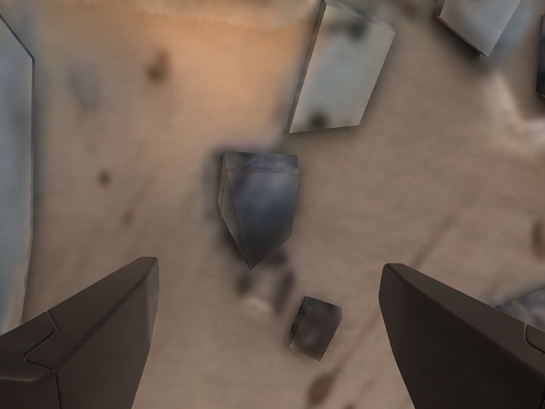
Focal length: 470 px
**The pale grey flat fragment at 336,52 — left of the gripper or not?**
no

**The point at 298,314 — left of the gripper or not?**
no

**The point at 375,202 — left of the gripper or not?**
no

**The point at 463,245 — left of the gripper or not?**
no

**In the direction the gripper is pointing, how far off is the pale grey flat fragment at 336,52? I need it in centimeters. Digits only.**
6.0

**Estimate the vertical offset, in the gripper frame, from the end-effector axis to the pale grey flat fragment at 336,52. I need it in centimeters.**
up by 4.9

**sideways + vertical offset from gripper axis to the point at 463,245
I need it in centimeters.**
right by 7.6, then down by 1.9

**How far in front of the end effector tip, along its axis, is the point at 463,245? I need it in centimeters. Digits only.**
6.0

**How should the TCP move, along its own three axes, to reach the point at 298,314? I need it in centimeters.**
right by 1.6, then down by 4.7, then forward by 5.6

